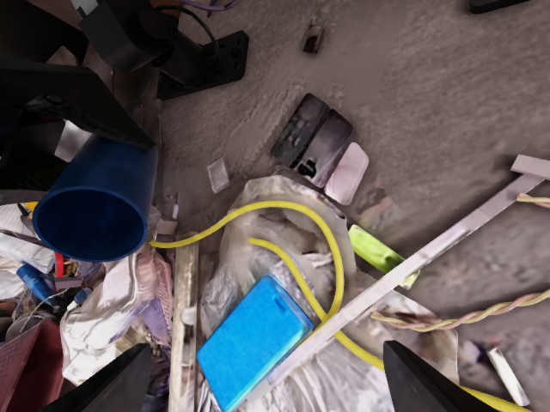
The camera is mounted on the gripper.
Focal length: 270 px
<question>From where the camera stands, is the long flat white strip at 305,349 or the dark rounded block at 301,130 closer?</question>
<answer>the long flat white strip</answer>
<question>Estimate how far from the lens the beige pole at 183,261 is. (in inches)</question>
<answer>about 14.5 in</answer>
<question>between the spot at pixel 407,385 and the blue plastic cup at 106,216 which is further from camera</question>
<answer>the blue plastic cup at 106,216</answer>
<question>What's the distance from my viewpoint to the spot at pixel 300,366? (in inches)</question>
<answer>about 11.0 in</answer>
